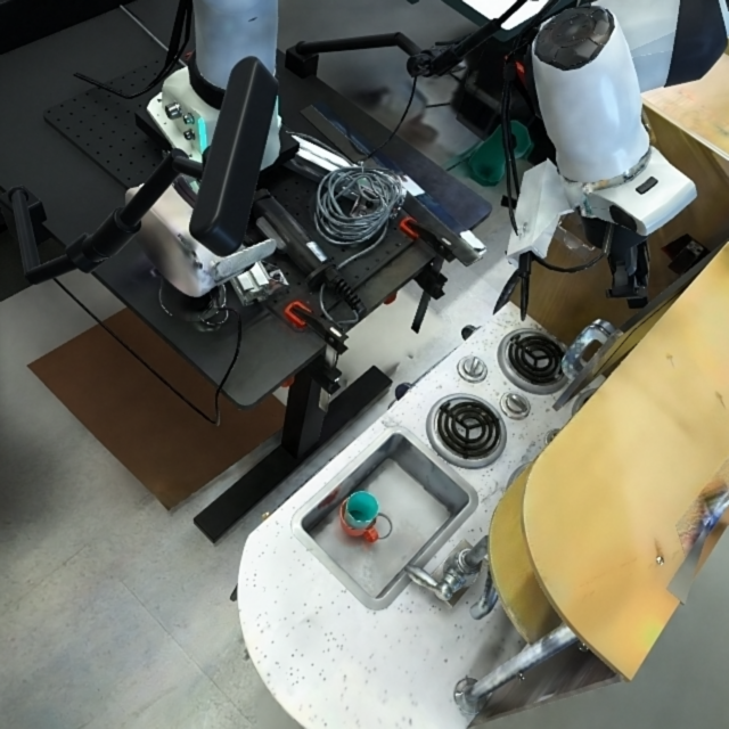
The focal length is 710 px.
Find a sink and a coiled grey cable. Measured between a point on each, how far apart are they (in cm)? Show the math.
Sink: at (415, 518), depth ≈ 114.2 cm
Coiled grey cable: at (390, 186), depth ≈ 114.7 cm
Offset in the image plane ≈ 53.5 cm
Depth offset = 114.7 − 114.2 = 0.5 cm
Total distance = √(offset in the image plane² + depth offset²) = √(53.5² + 0.5²) = 53.5 cm
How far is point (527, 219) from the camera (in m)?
0.748
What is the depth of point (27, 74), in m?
1.244
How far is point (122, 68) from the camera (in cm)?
129.2
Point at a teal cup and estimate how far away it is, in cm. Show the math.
Position in the image: (362, 501)
Opposite edges: (346, 503), (374, 517)
Apparent size = √((374 − 346)² + (517 − 503)²) = 31 px
Actual size ≈ 4.9 cm
Depth = focal length × actual size ÷ apparent size = 710 × 4.9 ÷ 31 = 112.2 cm
